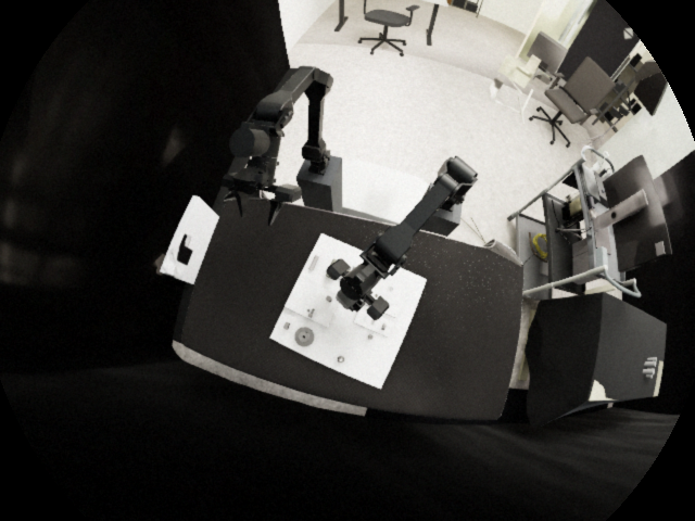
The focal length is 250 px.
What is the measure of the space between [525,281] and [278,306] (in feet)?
5.409

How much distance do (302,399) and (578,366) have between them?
5.289 ft

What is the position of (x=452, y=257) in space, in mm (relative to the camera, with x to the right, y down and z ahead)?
(366, -9, 831)

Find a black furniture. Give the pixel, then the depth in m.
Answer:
(589, 364), 0.762 m

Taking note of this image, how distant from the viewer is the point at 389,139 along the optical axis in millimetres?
1933

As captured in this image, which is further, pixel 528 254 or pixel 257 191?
pixel 528 254

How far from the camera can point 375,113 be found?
79.54 inches

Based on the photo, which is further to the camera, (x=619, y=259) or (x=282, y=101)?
(x=619, y=259)

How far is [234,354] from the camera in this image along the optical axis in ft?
2.414

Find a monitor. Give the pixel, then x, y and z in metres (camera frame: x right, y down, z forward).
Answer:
[629,212], at (1.291, -0.221, 0.618)

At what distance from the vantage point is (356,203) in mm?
1432

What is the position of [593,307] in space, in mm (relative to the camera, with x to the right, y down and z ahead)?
(1275, 245, 852)

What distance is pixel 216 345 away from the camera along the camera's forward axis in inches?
29.19

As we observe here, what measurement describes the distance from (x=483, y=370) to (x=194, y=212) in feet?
5.653

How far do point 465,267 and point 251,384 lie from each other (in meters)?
1.432

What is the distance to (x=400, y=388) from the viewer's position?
716mm

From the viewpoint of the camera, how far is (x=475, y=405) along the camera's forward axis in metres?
0.693

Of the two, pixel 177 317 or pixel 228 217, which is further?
pixel 177 317

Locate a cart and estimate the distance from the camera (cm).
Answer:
(573, 264), 115.9 cm

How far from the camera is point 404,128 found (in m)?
1.974
